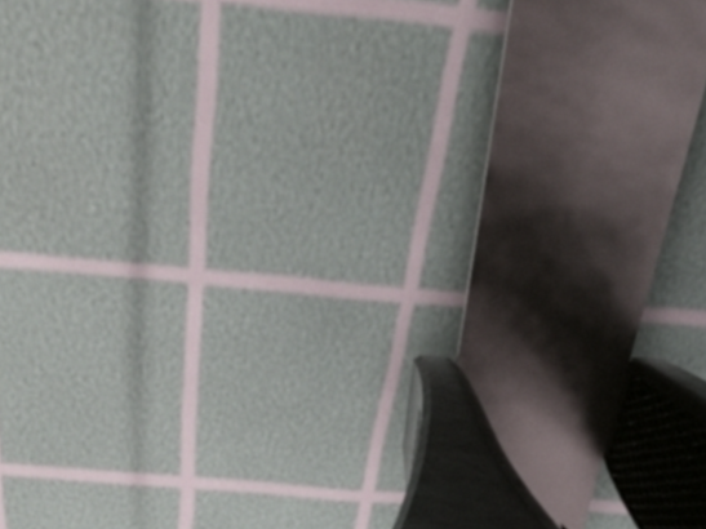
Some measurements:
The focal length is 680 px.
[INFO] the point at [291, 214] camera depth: 11.9cm
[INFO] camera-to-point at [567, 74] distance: 10.0cm
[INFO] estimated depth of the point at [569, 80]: 10.0cm
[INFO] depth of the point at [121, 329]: 12.4cm
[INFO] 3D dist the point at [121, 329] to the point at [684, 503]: 9.7cm
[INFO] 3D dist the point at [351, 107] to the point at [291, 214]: 2.1cm
